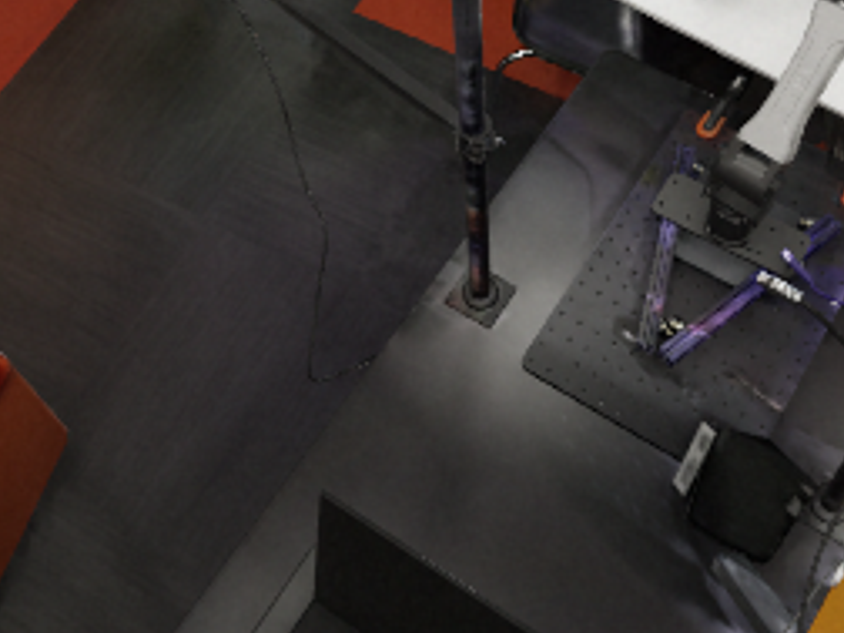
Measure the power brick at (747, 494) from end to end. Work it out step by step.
Real size ≈ 14.0 cm
Opposite edges: (683, 462), (796, 518)
Size in pixels = √((796 − 683)² + (518 − 462)²) = 126 px
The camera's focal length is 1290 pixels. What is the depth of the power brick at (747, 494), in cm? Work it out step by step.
Depth = focal length × real size ÷ size in pixels = 1290 × 14.0 ÷ 126 = 143.3 cm
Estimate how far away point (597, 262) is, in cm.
170.4
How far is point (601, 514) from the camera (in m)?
1.543
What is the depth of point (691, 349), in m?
1.620
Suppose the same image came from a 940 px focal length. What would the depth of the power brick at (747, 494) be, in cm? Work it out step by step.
Depth = focal length × real size ÷ size in pixels = 940 × 14.0 ÷ 126 = 104.4 cm
